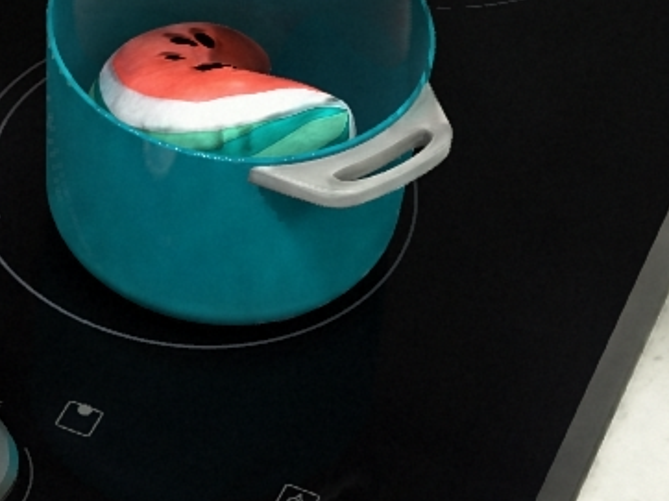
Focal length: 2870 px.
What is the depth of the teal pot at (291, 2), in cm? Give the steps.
True span ~ 11.1 cm
Opposite edges: (46, 99), (432, 90)
Span in pixels = sqrt((432 - 46)**2 + (99 - 90)**2) = 386 px
Distance = focal length * true span / span in pixels = 2870 * 11.1 / 386 = 82.5 cm
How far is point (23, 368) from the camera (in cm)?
84.2
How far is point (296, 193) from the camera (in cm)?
79.8
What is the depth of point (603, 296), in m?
0.890
